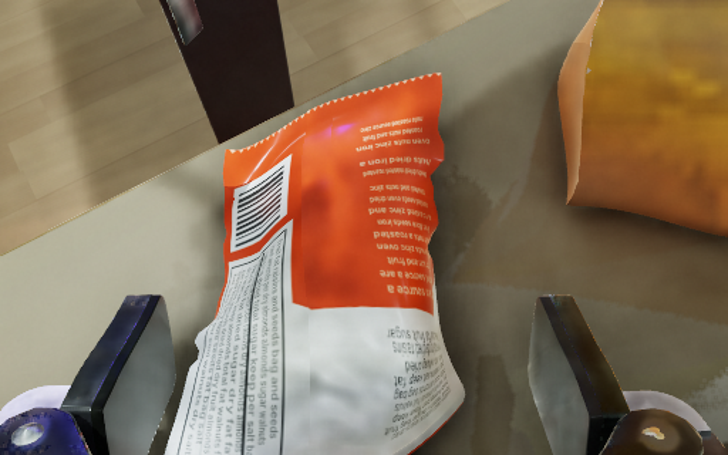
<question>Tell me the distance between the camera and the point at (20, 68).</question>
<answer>Somewhere near 49.6 inches.</answer>
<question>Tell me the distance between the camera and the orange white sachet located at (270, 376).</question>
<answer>About 5.4 inches.</answer>
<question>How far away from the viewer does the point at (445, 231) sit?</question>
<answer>7.1 inches or so.</answer>
